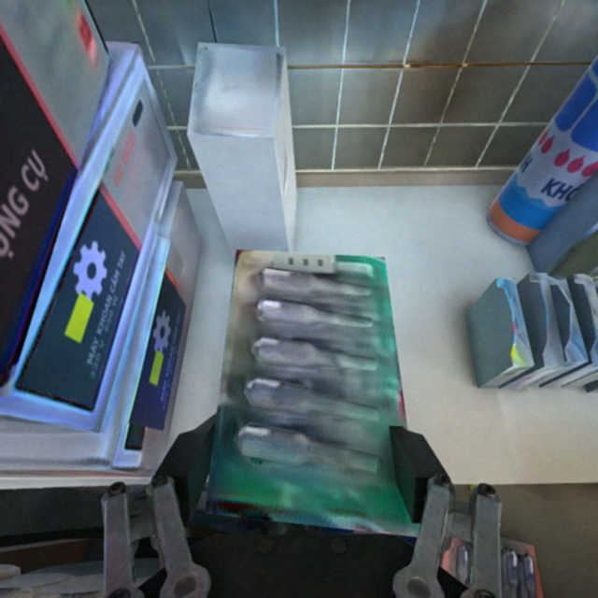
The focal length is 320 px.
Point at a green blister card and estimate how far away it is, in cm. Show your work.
Position in the image: (313, 327)
Endpoints: (311, 525), (341, 255)
Apparent size = √((341 − 311)² + (525 − 255)²) = 272 px
Actual size ≈ 14.2 cm
Distance from the camera = focal length × actual size ÷ apparent size = 320 × 14.2 ÷ 272 = 16.7 cm
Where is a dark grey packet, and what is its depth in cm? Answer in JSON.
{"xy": [510, 359], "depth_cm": 21.0}
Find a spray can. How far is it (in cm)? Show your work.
Position in the image: (562, 154)
Endpoints: (538, 138), (591, 176)
Apparent size = √((591 − 538)² + (176 − 138)²) = 65 px
Actual size ≈ 5.2 cm
Distance from the camera = focal length × actual size ÷ apparent size = 320 × 5.2 ÷ 65 = 25.6 cm
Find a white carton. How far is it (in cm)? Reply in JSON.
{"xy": [235, 163], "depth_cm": 19.9}
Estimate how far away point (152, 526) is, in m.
0.107
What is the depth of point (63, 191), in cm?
12.7
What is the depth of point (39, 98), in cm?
11.7
